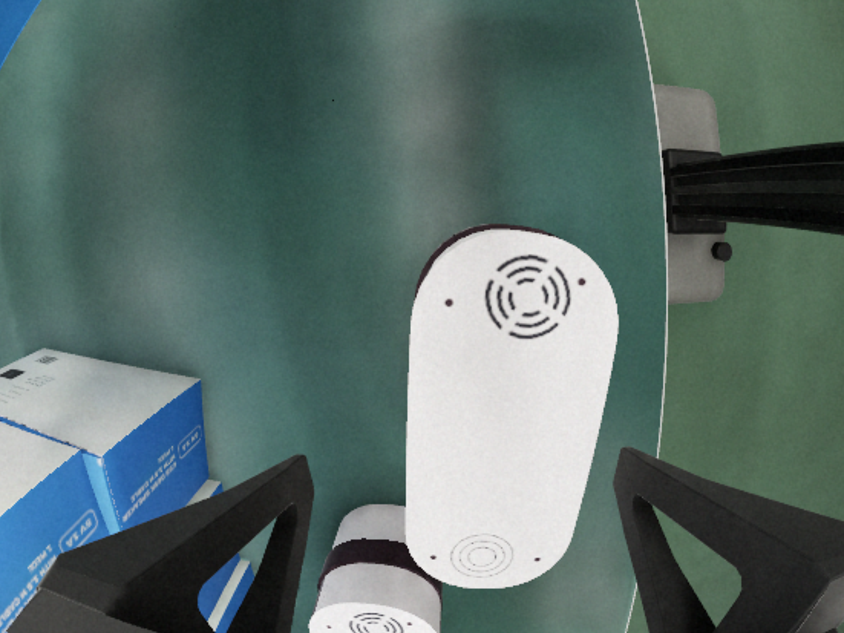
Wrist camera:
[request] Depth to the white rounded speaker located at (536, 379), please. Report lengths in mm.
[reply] 163 mm
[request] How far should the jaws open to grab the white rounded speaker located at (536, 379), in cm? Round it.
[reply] 8 cm
